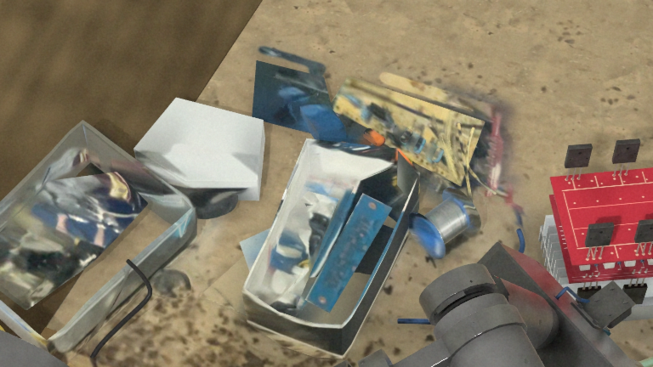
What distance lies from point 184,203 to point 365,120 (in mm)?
219

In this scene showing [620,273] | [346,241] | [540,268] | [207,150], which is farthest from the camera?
[207,150]

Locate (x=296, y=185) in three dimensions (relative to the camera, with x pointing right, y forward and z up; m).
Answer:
(-0.029, 1.264, -0.002)

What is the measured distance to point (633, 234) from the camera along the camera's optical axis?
113.4cm

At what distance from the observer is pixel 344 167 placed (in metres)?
1.29

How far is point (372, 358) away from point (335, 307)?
0.37 m

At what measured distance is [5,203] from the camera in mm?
1236

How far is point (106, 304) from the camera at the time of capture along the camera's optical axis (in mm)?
1188

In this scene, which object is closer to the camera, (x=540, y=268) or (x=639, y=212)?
(x=540, y=268)

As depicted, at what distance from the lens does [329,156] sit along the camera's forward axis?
1281 millimetres

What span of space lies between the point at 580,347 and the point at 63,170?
1.906ft

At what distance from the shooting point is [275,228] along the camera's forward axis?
3.978 ft

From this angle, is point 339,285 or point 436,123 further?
point 436,123

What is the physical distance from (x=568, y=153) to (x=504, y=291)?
0.29m

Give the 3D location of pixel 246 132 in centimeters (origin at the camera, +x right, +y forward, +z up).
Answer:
(-8.1, 130.9, 5.2)

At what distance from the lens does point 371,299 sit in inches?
47.11

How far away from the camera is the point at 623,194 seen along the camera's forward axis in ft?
3.81
